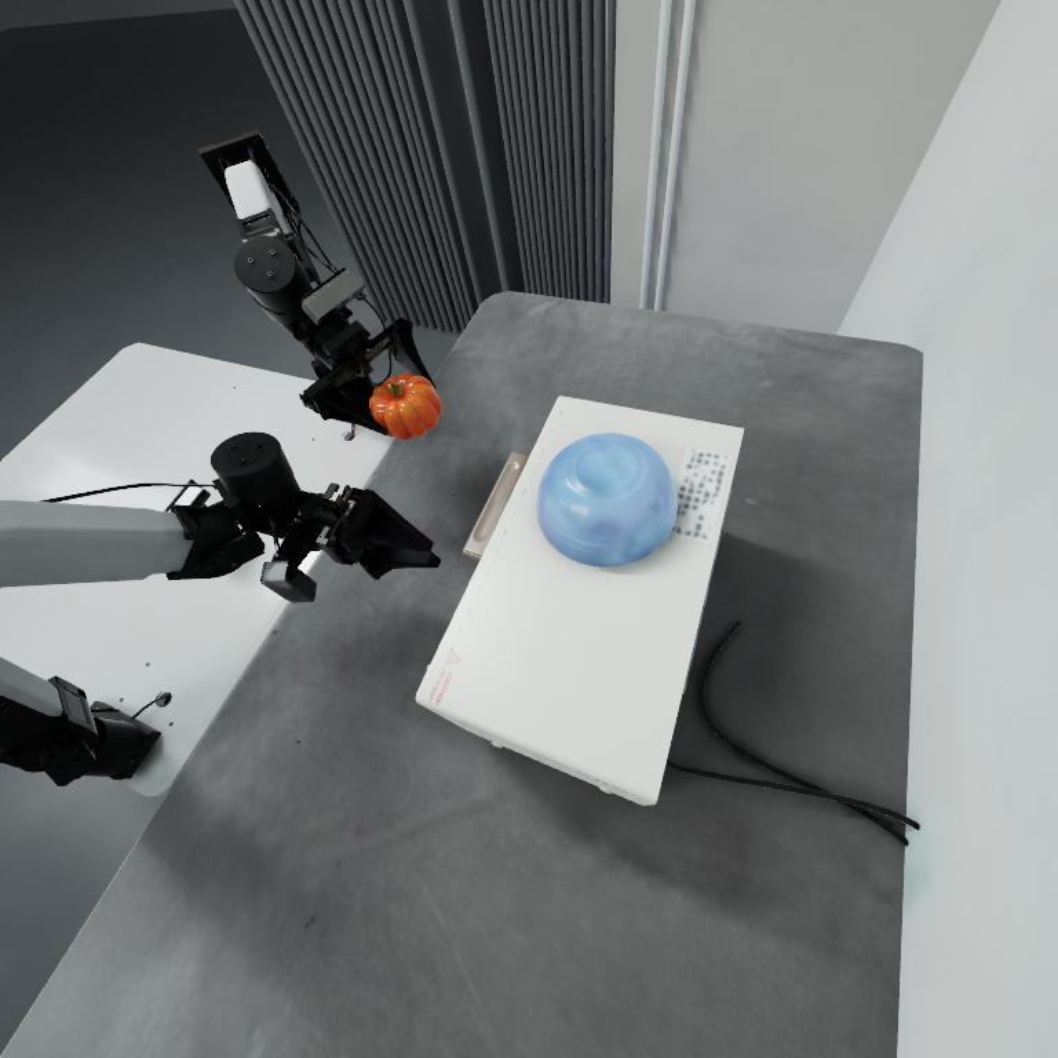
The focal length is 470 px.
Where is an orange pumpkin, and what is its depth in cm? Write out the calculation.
Pixel: (393, 404)
Edges: (385, 380), (427, 430)
Apparent size = √((427 - 385)² + (430 - 380)²) = 65 px
Real size ≈ 7.3 cm
Distance = focal length × real size / apparent size = 470 × 7.3 / 65 = 52.8 cm
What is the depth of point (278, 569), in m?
0.441
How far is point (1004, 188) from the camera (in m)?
0.642
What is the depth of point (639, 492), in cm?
39.4
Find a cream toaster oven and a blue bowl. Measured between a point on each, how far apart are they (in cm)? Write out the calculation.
Cream toaster oven: at (524, 620), depth ≈ 41.1 cm
Blue bowl: at (613, 515), depth ≈ 39.2 cm
Offset across the image ≈ 11.7 cm
Depth offset = 41.1 - 39.2 = 1.9 cm
Straight-line distance = √(offset across the image² + depth offset²) = √(11.7² + 1.9²) = 11.9 cm
